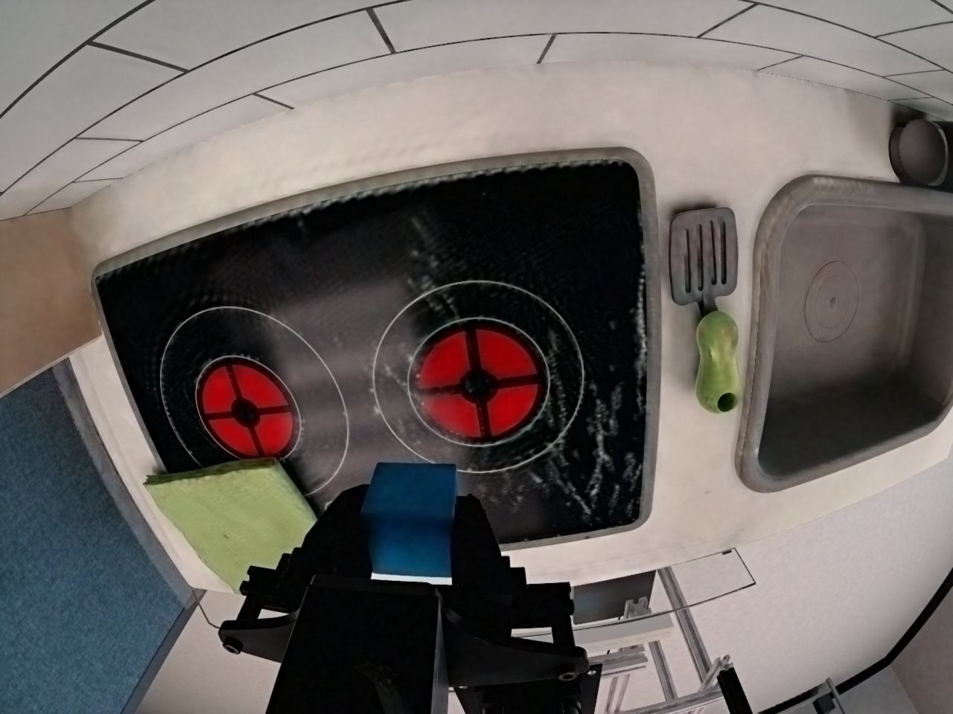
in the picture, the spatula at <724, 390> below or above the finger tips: Above.
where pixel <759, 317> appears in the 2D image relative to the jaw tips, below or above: Above.
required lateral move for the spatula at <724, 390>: Right.
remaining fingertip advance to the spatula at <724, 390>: 0.03 m.
